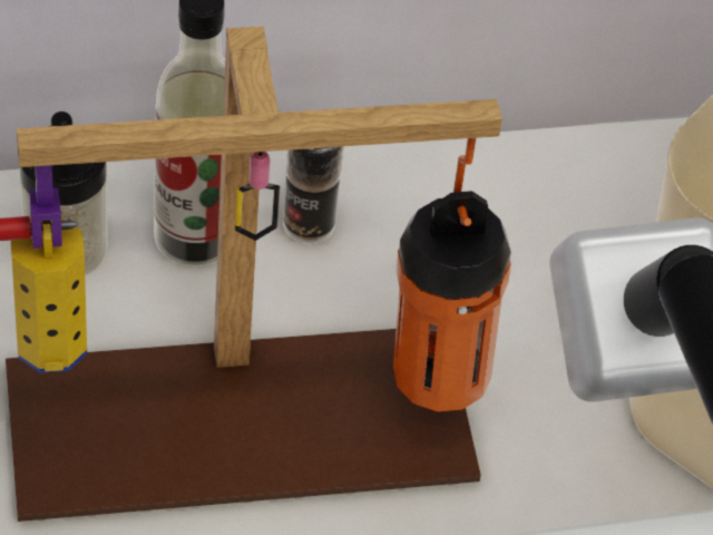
How far is the orange canister seen at (467, 361) from where the picture was taken, in m? -> 1.66 m.
Distance from camera to the black domed lid seen at (440, 261): does it exceed 2 m? Yes or no? -> No.
How far from the camera would you say the wooden hanging rack seen at (69, 429) is, in m? -> 1.73 m.
please estimate depth for pixel (50, 242)
In m, please. -> 1.52 m.
Which lies at a shorter distance from the camera: pixel (329, 422) or pixel (51, 151)? -> Pixel (51, 151).
Where along the depth axis is pixel (425, 272), counting from the camera, in m? -> 1.59 m.
